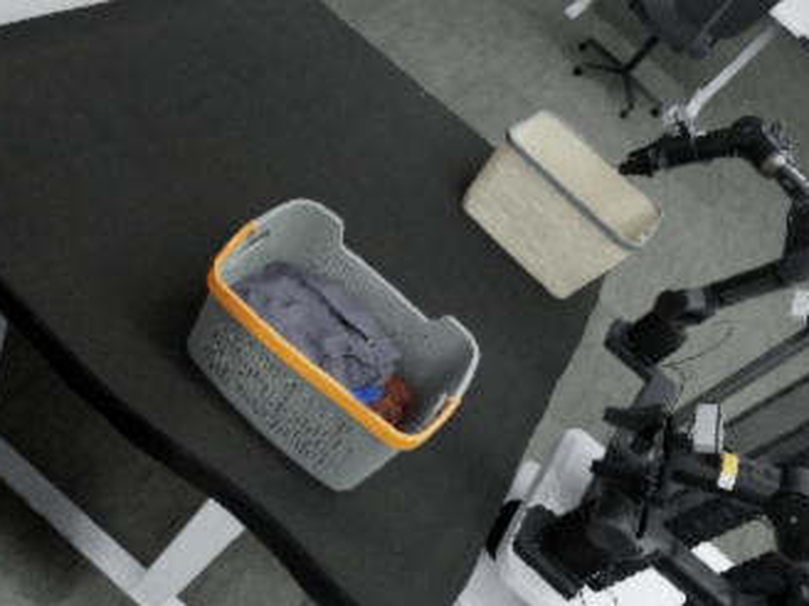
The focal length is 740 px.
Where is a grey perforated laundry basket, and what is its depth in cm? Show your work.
Pixel: (371, 452)
Edge pixels: (219, 255), (428, 437)
Size in pixels = sqrt((428 - 219)^2 + (437 - 255)^2) = 277 px
Real size: about 36.8 cm
Distance = focal length * real size / size in pixels = 740 * 36.8 / 277 = 98.3 cm
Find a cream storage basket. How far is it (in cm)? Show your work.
Pixel: (566, 213)
Edge pixels: (498, 146), (618, 262)
Size in pixels = sqrt((618 - 498)^2 + (262 - 146)^2) = 167 px
Real size: about 33.8 cm
Distance = focal length * real size / size in pixels = 740 * 33.8 / 167 = 149.8 cm
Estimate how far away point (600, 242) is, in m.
1.47
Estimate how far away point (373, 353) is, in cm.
113.2
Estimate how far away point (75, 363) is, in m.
1.02
